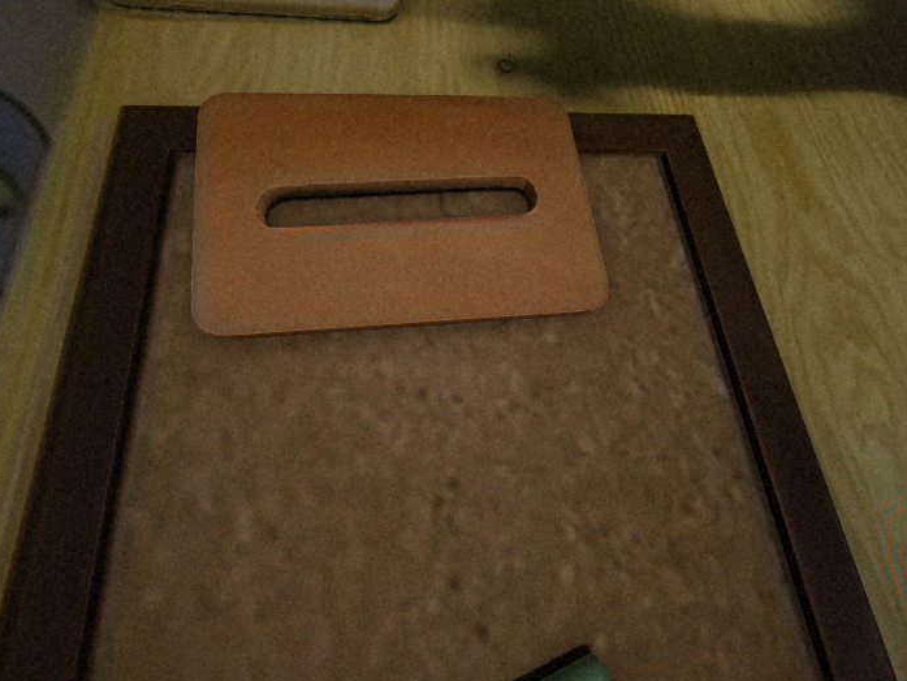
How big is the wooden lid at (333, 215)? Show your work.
True span ≈ 17.6 cm
Endpoints: (194, 215), (592, 215)
Apparent span = 592 - 194 = 398 px
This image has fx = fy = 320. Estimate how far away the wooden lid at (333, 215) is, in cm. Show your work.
Distance = focal length × true span / apparent span = 320 × 17.6 / 398 = 14.2 cm
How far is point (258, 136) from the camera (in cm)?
14.3
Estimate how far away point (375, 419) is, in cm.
12.7
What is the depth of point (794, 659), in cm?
11.7
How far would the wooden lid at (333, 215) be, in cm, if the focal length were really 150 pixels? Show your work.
Distance = focal length × true span / apparent span = 150 × 17.6 / 398 = 6.6 cm
